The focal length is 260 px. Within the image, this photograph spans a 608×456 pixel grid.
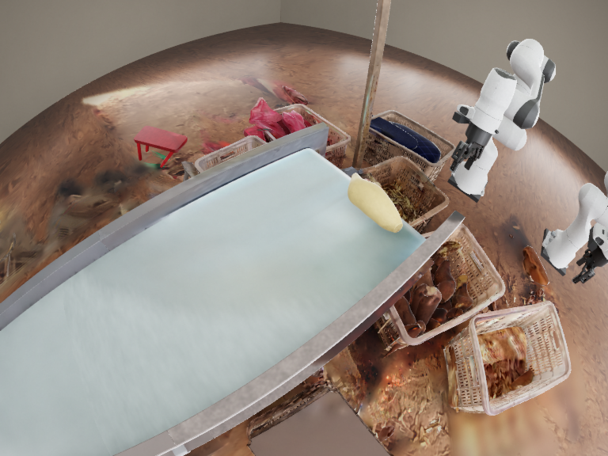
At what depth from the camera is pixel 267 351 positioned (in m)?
0.474

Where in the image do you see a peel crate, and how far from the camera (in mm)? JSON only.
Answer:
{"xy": [441, 202], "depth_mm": 1117}

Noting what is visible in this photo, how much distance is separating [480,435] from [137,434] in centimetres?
119.9

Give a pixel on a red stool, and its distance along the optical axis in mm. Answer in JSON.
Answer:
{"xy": [155, 134], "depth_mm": 1451}

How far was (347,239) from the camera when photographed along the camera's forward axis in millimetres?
643

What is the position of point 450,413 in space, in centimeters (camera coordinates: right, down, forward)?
(58.3, 74.2, 75.1)

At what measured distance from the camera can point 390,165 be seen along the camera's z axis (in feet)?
4.134

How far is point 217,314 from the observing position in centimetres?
51.6

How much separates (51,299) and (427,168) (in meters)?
1.698

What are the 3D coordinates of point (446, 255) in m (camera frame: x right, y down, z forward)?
(0.616, 0.118, 1.022)

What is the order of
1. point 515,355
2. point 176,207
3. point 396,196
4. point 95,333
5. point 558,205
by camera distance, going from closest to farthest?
point 95,333, point 176,207, point 515,355, point 396,196, point 558,205

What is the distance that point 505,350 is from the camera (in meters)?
0.821

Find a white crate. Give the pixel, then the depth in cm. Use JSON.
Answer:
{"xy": [537, 312], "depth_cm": 80.3}

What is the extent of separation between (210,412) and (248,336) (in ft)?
0.580

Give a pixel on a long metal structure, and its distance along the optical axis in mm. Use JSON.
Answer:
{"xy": [359, 318], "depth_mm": 460}

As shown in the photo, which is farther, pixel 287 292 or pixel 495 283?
pixel 495 283

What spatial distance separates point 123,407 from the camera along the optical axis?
36.5cm

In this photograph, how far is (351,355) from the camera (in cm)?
92.4

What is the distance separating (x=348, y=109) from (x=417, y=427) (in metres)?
2.259

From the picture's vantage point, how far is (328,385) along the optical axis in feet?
2.733

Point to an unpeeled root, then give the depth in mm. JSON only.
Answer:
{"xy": [423, 309], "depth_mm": 885}

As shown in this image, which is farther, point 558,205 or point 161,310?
point 558,205
